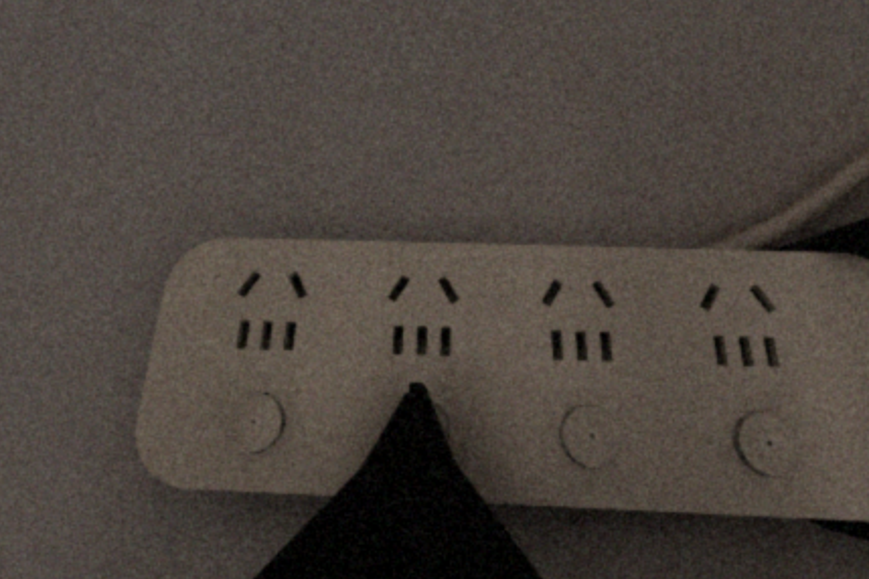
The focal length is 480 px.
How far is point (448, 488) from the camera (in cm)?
6.7
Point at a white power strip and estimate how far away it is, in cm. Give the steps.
Position in the image: (778, 401)
Opposite edges: (549, 505), (561, 244)
Size in pixels = √((561 - 549)² + (505 - 244)²) = 261 px
Actual size ≈ 6.7 cm
Depth = focal length · actual size / size in pixels = 480 · 6.7 / 261 = 12.3 cm
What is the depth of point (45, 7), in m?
0.213
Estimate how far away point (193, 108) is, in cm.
19.3
